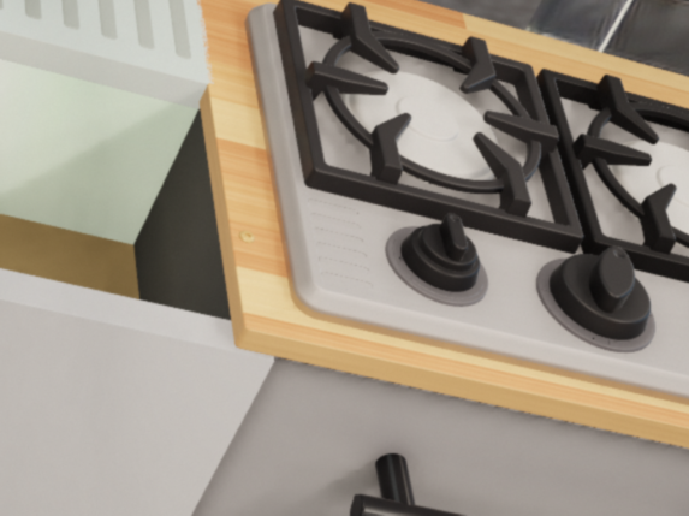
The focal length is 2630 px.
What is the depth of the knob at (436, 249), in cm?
117.3
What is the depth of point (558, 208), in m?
1.23
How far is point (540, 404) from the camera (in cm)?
114.4
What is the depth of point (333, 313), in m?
1.11
